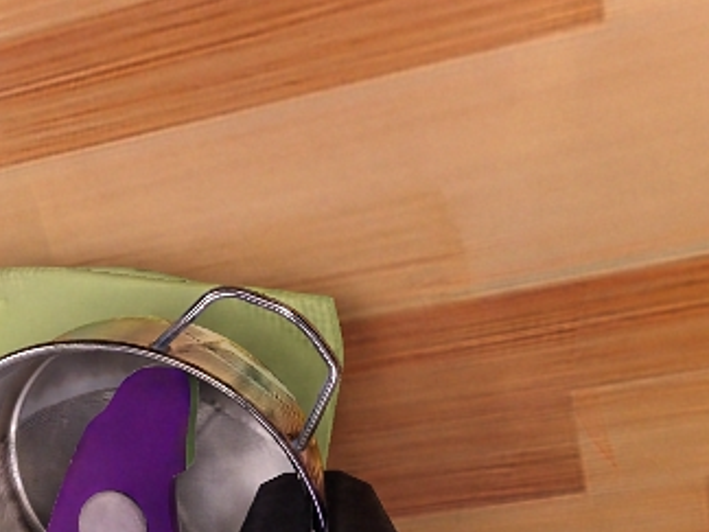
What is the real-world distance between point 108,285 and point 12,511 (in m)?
0.066

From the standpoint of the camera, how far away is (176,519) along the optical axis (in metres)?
0.170

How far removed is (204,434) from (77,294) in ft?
0.155

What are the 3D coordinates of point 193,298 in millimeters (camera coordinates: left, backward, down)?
(40, -179, 8)

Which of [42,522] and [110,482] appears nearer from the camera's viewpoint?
[110,482]

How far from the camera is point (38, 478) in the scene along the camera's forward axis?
187 millimetres

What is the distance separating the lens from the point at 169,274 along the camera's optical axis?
0.613 feet

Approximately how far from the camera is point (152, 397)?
165 mm

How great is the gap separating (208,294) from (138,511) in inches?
2.43

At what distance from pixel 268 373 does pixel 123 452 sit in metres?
0.038

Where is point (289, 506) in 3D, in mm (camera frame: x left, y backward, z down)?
(13, -153, 50)

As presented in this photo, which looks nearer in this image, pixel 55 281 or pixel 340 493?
pixel 340 493

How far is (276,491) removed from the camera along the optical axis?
158mm

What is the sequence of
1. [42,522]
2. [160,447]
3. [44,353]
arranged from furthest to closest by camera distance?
[42,522] → [160,447] → [44,353]

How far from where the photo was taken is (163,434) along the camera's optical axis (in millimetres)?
165

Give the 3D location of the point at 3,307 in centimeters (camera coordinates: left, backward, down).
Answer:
(9.0, -18.3, 1.1)

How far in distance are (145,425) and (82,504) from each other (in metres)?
0.026

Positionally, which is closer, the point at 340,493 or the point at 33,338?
the point at 340,493

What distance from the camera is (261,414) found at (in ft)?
0.471

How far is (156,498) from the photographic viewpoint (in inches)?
6.56

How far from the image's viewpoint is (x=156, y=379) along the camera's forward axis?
0.164 metres

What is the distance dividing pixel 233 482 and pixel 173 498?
0.018 m

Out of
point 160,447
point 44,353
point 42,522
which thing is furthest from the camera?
point 42,522
